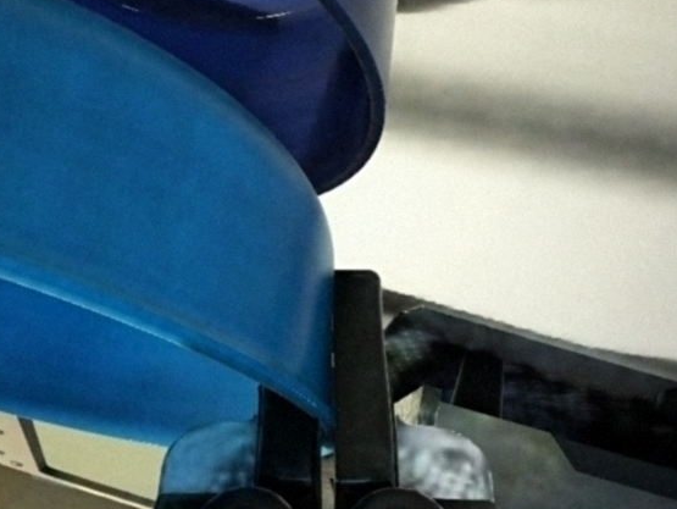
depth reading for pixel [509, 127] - 24.7 centimeters
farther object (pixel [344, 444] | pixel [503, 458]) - pixel [503, 458]
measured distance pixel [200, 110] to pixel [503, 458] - 30.2 centimeters
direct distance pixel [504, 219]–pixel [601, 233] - 3.0 centimeters
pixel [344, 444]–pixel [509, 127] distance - 15.1 centimeters
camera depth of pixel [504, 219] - 29.5 centimeters
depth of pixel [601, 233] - 29.0 centimeters
